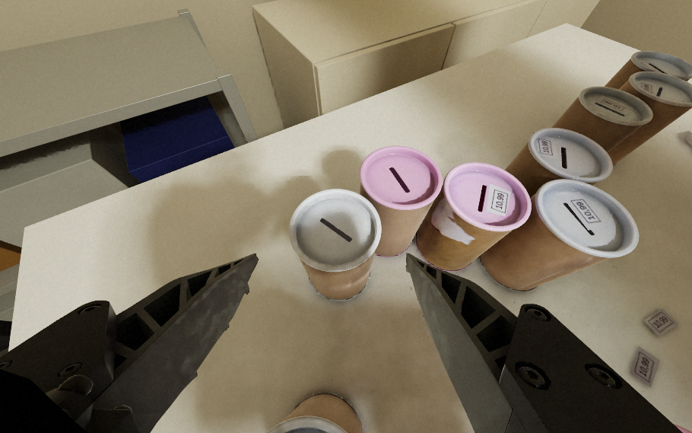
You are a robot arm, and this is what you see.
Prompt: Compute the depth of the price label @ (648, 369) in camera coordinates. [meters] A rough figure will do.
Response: Roughly 0.22 meters from the viewpoint.

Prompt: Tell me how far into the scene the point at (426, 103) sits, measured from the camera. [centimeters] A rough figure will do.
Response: Roughly 44 centimeters from the viewpoint.

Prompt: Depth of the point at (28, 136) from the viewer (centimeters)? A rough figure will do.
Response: About 42 centimeters from the camera.

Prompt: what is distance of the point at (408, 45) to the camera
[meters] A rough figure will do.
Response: The camera is 0.64 meters from the point at (408, 45).

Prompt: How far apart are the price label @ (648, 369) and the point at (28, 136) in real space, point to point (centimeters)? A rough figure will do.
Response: approx 91 centimeters

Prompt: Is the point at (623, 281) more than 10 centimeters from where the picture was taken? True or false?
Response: true

